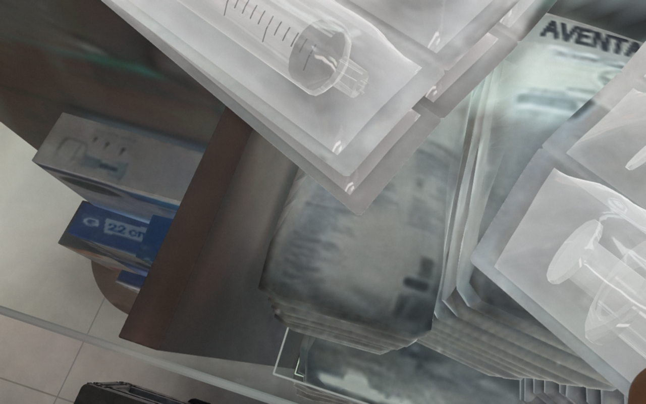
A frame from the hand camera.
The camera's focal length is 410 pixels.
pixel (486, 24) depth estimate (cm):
14
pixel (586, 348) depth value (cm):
12
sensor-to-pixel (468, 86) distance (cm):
16
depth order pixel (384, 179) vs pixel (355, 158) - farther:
pixel (384, 179)
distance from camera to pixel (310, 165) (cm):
15
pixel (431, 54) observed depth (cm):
14
